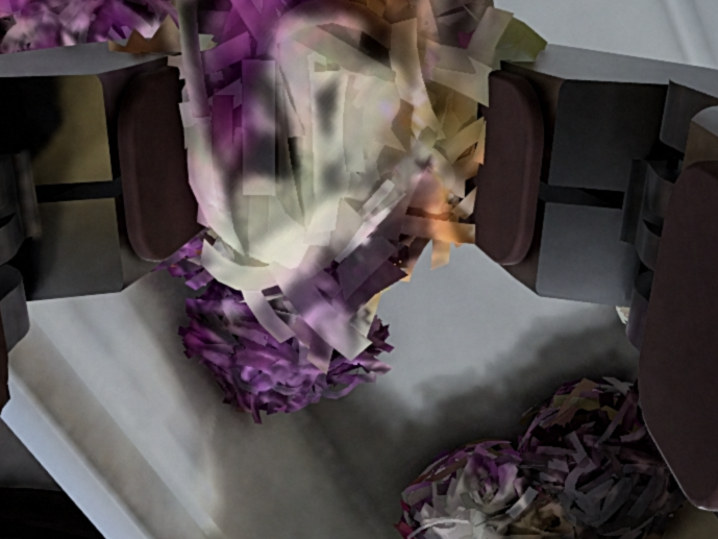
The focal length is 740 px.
depth at the spot at (x=543, y=466) (centimeters)	31.1
depth at the spot at (x=269, y=280) (centimeters)	13.1
depth at the spot at (x=198, y=530) (centimeters)	26.1
depth at the spot at (x=18, y=449) (centimeters)	35.8
depth at the spot at (x=644, y=9) (centimeters)	28.3
